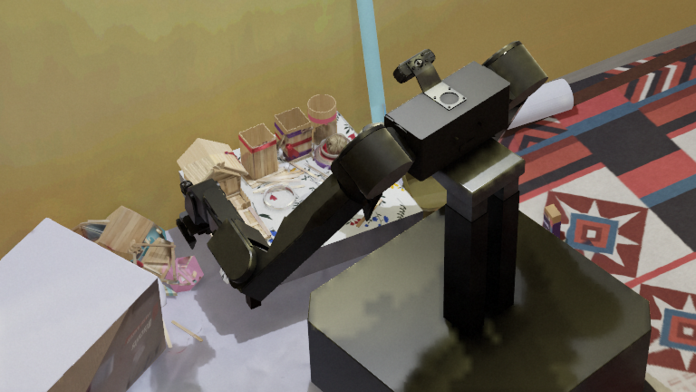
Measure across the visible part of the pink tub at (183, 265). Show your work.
Actual size ≈ 8.8 cm
Edges: (183, 256), (188, 291)
Apparent size = √((188 − 183)² + (291 − 256)²) = 35 px
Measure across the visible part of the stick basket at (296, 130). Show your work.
Actual size ≈ 13.1 cm
Edges: (291, 109), (297, 161)
Apparent size = √((297 − 291)² + (161 − 109)²) = 52 px
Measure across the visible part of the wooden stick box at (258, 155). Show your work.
Actual size ≈ 12.6 cm
Edges: (256, 127), (261, 177)
Apparent size = √((261 − 256)² + (177 − 127)²) = 50 px
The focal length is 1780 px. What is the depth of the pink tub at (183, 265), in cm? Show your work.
Distance = focal length × actual size ÷ apparent size = 1780 × 8.8 ÷ 35 = 447.5 cm
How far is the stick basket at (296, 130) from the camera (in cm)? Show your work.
Distance = focal length × actual size ÷ apparent size = 1780 × 13.1 ÷ 52 = 448.4 cm
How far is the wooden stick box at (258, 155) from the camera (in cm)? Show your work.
Distance = focal length × actual size ÷ apparent size = 1780 × 12.6 ÷ 50 = 448.6 cm
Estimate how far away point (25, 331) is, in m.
3.995
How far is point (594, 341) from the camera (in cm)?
394.7
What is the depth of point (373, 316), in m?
4.021
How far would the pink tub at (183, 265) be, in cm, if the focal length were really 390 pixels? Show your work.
Distance = focal length × actual size ÷ apparent size = 390 × 8.8 ÷ 35 = 98.1 cm
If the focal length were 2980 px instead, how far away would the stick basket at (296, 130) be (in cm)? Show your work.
Distance = focal length × actual size ÷ apparent size = 2980 × 13.1 ÷ 52 = 750.7 cm
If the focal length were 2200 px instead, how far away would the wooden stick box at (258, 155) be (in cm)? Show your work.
Distance = focal length × actual size ÷ apparent size = 2200 × 12.6 ÷ 50 = 554.4 cm
